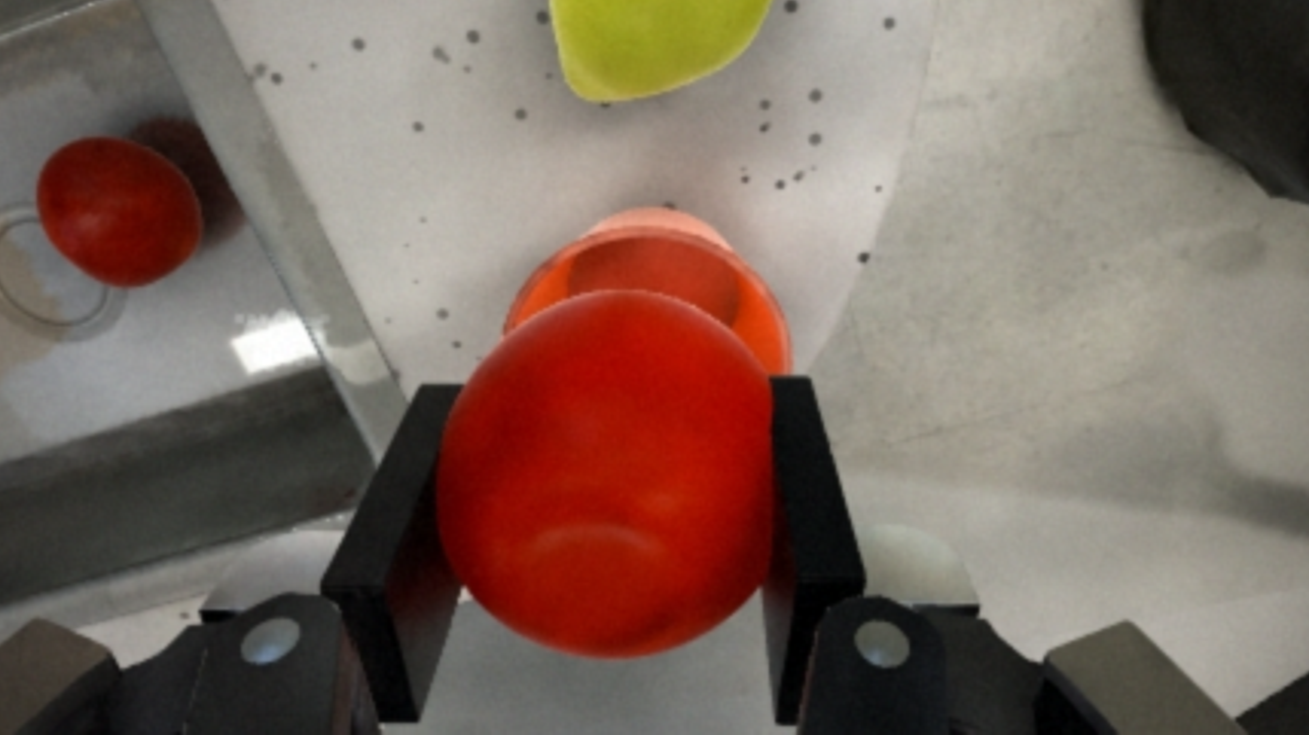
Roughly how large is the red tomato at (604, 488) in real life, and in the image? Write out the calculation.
Real size ≈ 4.2 cm
Endpoints: (604, 289), (604, 658)
Apparent size = 658 - 289 = 369 px
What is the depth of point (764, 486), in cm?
9.3
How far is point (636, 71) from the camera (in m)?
0.15
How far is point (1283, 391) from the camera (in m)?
0.85
